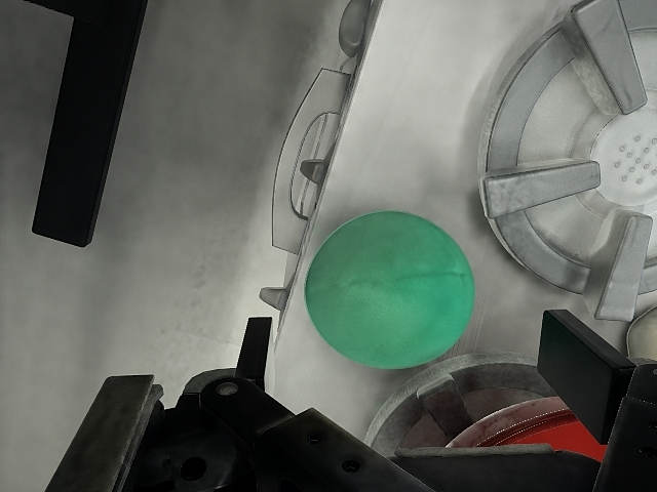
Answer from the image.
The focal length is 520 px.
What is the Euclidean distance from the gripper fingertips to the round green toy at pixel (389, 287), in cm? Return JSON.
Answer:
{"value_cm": 1.7}
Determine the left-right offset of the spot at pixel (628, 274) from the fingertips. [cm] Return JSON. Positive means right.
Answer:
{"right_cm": 10.9}
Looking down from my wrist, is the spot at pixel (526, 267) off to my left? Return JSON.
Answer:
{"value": false}
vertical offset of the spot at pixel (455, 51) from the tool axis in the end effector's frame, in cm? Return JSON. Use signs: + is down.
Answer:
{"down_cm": -9.2}
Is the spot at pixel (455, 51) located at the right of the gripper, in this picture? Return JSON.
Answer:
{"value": true}
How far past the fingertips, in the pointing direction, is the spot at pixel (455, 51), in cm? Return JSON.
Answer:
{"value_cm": 7.5}
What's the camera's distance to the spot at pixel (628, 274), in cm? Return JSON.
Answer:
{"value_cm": 22.4}
